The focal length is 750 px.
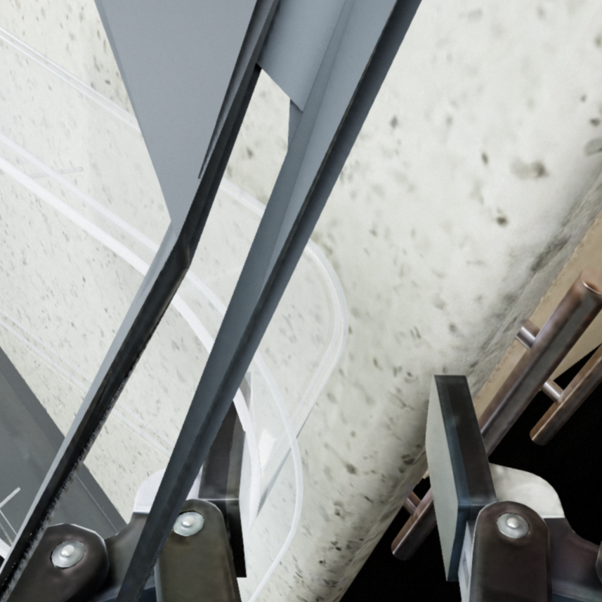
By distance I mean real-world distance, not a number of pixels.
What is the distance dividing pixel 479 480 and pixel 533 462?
0.41 metres

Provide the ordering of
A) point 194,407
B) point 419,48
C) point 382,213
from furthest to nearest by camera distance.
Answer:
point 382,213 → point 419,48 → point 194,407

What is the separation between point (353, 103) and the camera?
0.07 m

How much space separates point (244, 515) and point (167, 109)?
0.09m

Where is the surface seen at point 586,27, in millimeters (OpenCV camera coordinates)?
(45, -43, 120)

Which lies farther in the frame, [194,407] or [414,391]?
[414,391]

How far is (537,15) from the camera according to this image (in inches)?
4.93

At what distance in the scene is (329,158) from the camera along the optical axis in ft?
0.23

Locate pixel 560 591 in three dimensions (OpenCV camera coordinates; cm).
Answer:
(4.1, 4.6, 11.7)

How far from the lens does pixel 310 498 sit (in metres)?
0.25

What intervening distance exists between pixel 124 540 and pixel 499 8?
0.363 ft

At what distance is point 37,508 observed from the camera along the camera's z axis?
0.07 meters

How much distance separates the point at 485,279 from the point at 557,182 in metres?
0.03

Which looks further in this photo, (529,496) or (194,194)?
(529,496)

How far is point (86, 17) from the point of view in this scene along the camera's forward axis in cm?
23.8

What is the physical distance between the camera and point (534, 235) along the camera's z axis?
147 mm

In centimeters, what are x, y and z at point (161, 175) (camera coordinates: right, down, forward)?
(-1.3, -1.2, 7.1)

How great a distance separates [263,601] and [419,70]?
0.799ft

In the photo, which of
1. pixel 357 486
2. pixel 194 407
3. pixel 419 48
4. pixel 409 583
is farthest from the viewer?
pixel 409 583

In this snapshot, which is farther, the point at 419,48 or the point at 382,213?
the point at 382,213

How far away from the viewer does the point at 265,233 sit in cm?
6.5

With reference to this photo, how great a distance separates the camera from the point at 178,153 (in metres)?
0.07

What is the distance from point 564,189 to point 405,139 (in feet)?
0.12
